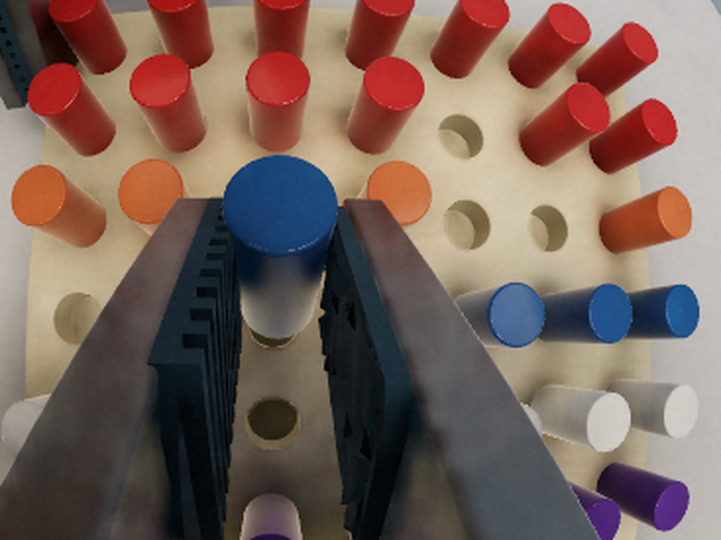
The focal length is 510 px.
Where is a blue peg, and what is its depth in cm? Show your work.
Location: (277, 240)
Opposite edges: (234, 247), (328, 247)
Size in the image = 328 - 234 = 94 px
Physical size ≈ 1.2 cm
Distance from the camera = focal length · physical size / size in the image = 510 · 1.2 / 94 = 6.5 cm
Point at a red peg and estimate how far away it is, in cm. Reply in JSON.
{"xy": [478, 2], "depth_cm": 11.0}
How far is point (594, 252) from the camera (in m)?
0.13
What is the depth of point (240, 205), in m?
0.06
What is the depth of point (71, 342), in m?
0.13
